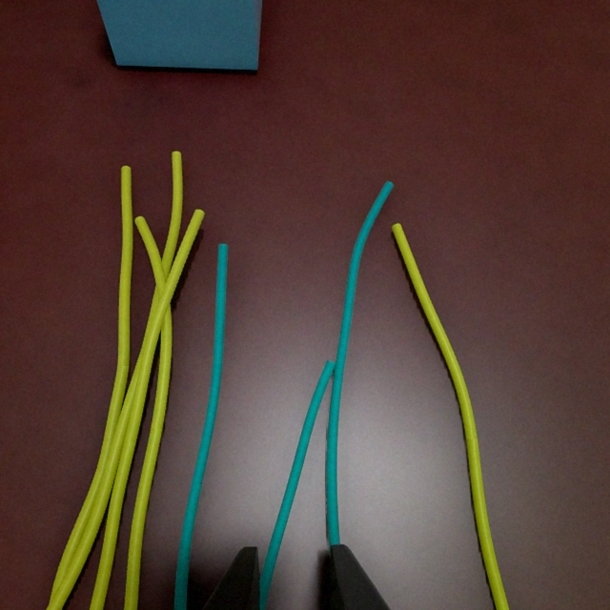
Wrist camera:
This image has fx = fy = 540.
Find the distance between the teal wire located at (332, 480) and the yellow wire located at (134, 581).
1.8 inches

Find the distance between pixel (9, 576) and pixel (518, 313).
5.1 inches

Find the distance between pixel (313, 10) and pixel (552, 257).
4.4 inches

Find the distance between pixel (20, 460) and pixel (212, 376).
1.8 inches

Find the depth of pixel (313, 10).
7.1 inches

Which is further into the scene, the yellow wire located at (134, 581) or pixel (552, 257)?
pixel (552, 257)

